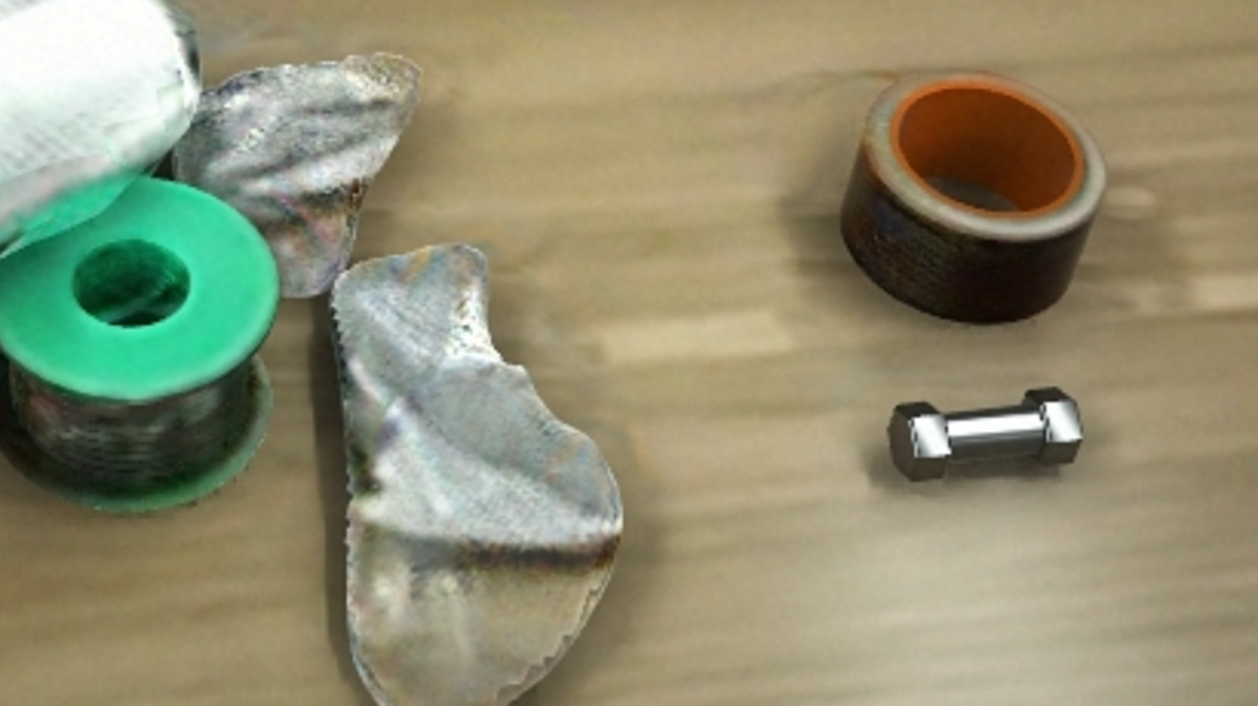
[request] Can I get the width of the small black orange ring at (983, 256) (centimetres)? Format: JSON
[reply] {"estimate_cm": 4.4}
[request] Give me the range from the camera to the crumpled foil scrap at (443, 584). [centimetres] Format: JSON
[reply] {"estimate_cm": 39.4}
